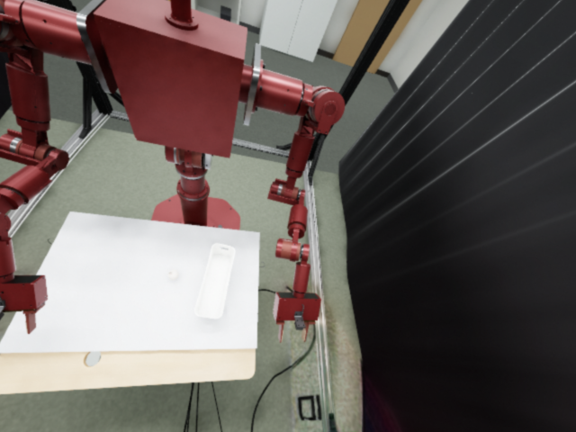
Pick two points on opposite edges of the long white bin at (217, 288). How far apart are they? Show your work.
True size ≈ 28.9 cm
Edge pixels: (207, 317), (222, 244)
Apparent size = √((222 − 207)² + (317 − 244)²) = 75 px
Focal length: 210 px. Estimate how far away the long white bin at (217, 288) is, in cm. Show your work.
Depth = focal length × true size / apparent size = 210 × 28.9 / 75 = 80.9 cm
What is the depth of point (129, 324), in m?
0.748
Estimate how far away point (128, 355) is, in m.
0.723
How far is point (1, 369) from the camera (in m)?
0.632
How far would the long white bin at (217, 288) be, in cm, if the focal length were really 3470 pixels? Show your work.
Depth = focal length × true size / apparent size = 3470 × 28.9 / 75 = 1337.1 cm
